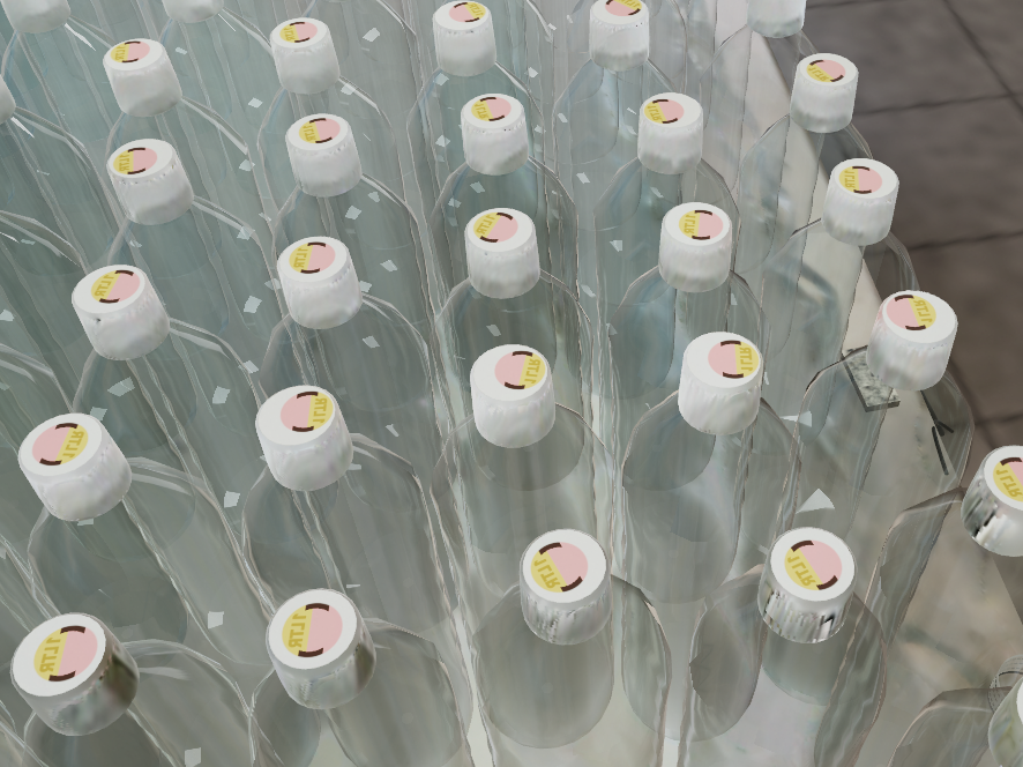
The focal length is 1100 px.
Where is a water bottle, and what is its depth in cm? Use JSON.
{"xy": [602, 691], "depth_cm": 35.6}
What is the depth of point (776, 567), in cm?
33.6
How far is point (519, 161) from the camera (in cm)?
49.2
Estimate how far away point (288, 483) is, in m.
0.377
